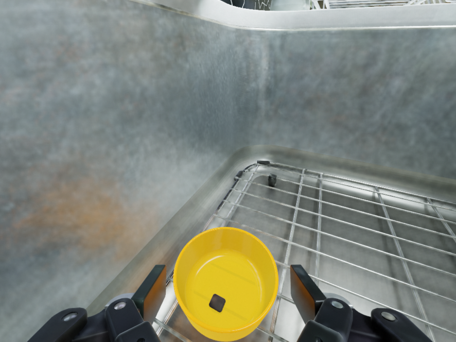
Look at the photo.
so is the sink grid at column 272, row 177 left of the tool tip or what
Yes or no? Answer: No
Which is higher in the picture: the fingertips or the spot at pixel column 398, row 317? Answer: The fingertips
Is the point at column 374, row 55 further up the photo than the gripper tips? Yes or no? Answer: Yes
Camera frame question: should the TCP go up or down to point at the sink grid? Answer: Up
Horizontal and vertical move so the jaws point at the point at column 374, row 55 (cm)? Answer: 18.5 cm right; 21.5 cm up
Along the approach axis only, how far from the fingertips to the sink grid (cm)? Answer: 14.4 cm
